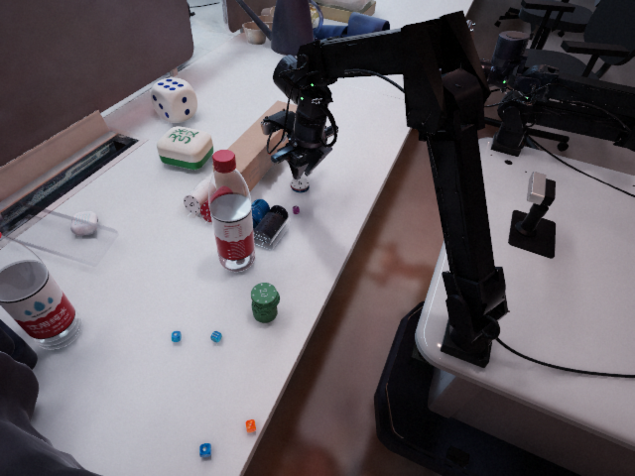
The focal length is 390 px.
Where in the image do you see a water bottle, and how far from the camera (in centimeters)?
(35, 301), 48.5 centimeters

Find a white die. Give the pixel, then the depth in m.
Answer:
[170,103], 0.932 m

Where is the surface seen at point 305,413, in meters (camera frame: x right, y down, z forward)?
(-0.039, 0.555, 1.244)

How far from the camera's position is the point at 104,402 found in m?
0.52

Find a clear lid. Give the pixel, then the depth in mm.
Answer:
[66, 239], 669 mm

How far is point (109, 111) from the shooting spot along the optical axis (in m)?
1.00

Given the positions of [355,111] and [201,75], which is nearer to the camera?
[355,111]

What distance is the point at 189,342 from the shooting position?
0.58m

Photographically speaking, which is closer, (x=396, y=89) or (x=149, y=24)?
(x=149, y=24)

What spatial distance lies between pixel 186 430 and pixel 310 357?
2.956 ft

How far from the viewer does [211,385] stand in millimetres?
542

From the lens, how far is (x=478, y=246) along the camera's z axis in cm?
49.6

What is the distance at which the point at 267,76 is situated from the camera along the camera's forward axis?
1.19m

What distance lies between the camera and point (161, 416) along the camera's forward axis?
0.51 metres

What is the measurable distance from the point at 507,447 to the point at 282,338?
0.87 m

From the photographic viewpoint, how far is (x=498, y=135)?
0.97 metres

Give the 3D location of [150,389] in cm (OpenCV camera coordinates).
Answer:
(-22.7, 20.6, 53.3)

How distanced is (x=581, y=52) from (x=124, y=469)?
210.8 cm

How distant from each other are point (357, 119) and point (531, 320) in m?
0.66

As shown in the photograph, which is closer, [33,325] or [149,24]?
[33,325]

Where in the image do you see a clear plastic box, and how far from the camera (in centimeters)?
[269, 242], 70.3 centimeters
